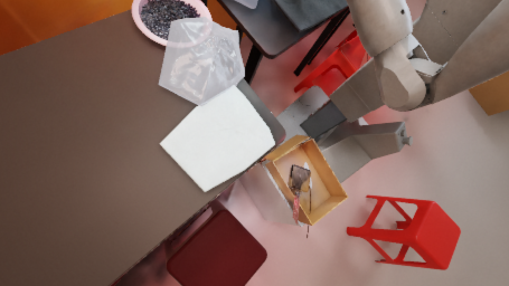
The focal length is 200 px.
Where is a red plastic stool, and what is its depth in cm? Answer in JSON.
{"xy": [439, 241], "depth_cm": 108.3}
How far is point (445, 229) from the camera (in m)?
1.11
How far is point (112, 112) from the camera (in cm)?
44.8
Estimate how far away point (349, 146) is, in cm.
99.7
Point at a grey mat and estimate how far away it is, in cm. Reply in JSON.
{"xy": [314, 10], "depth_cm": 68.4}
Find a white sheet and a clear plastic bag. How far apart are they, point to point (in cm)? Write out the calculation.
White sheet: pixel (225, 141), depth ≈ 50.1 cm
Clear plastic bag: pixel (190, 58), depth ≈ 48.7 cm
Offset in the image plane ≈ 21.6 cm
Depth offset = 50.1 − 48.7 = 1.4 cm
Distance = √(offset in the image plane² + depth offset²) = √(21.6² + 1.4²) = 21.6 cm
